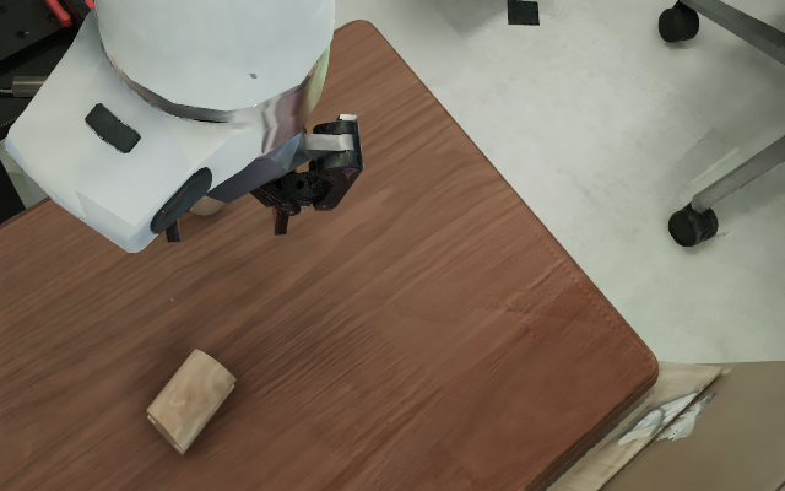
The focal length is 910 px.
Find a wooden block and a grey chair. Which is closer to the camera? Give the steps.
Wooden block: at (210, 378), depth ≈ 54.4 cm
Grey chair: at (681, 224), depth ≈ 149.3 cm
Depths: 54.4 < 149.3
Answer: wooden block
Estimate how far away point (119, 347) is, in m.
0.57
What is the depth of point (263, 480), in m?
0.56
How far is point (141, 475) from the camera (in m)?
0.55
